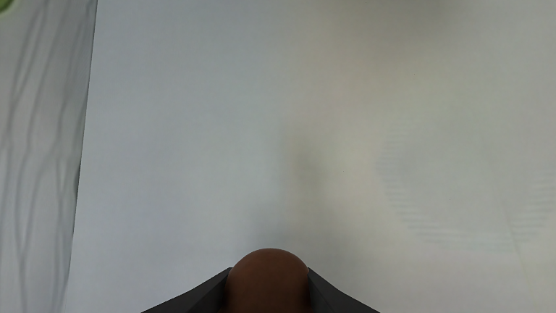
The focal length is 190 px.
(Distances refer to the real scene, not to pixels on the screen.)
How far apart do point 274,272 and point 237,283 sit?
0.014 m

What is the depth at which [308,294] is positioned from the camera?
0.240 feet

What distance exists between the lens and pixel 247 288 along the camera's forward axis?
7.0cm

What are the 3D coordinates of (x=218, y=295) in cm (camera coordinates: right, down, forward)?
(-2.1, 4.9, 6.9)

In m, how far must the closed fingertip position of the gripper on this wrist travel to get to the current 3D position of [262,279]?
0.026

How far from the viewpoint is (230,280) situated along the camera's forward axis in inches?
2.98

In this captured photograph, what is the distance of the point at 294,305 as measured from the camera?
68 mm

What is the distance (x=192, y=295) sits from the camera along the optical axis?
58mm

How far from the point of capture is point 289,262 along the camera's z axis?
0.081m

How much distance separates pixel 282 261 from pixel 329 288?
22 millimetres

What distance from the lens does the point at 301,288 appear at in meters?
0.073

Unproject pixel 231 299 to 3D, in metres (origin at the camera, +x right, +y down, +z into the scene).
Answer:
(-0.017, 0.052, 0.070)

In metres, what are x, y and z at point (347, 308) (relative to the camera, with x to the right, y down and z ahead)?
(0.018, 0.039, 0.050)

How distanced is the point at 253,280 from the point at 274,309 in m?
0.012

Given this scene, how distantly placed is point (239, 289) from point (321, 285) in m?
0.030

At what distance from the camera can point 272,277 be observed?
0.240ft

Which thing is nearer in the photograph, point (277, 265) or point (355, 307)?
point (355, 307)

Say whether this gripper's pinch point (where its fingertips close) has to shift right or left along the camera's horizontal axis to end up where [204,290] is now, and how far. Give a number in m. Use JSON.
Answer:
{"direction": "left", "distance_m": 0.019}

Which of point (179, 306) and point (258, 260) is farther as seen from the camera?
point (258, 260)

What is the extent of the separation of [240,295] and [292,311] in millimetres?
19

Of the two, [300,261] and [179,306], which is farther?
[300,261]

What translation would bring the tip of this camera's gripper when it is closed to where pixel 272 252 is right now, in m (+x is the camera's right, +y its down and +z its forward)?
(0.002, -0.018, -0.010)

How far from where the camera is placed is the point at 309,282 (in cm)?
7.5
